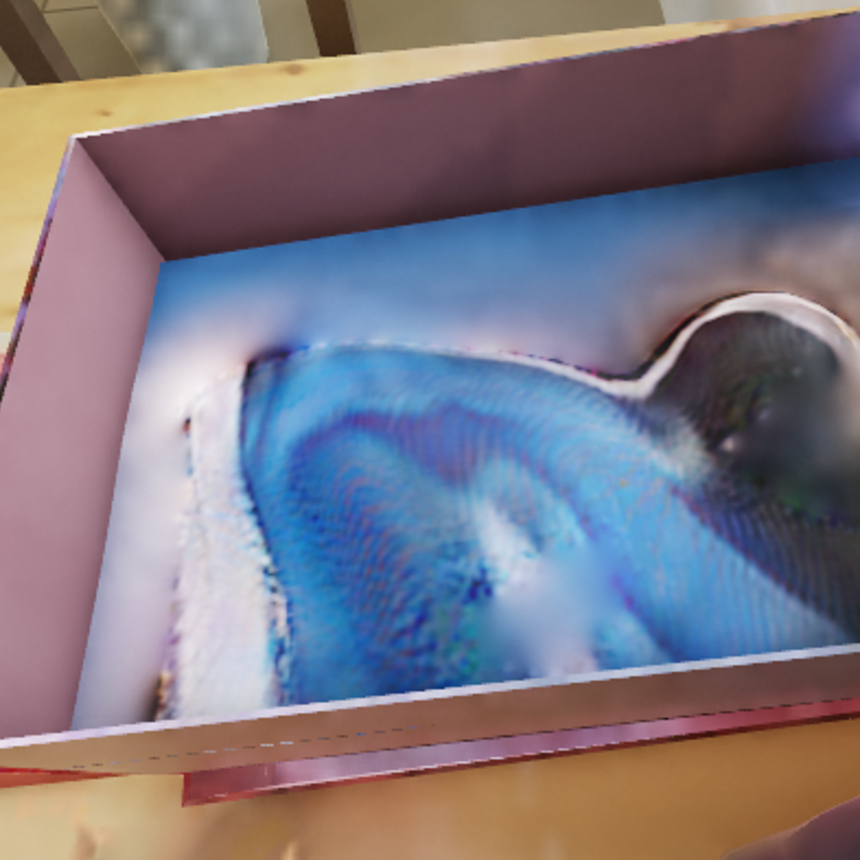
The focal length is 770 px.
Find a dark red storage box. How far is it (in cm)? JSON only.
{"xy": [745, 95], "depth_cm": 26.8}
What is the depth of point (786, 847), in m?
0.240
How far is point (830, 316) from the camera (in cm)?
23.5
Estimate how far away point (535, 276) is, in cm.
27.5
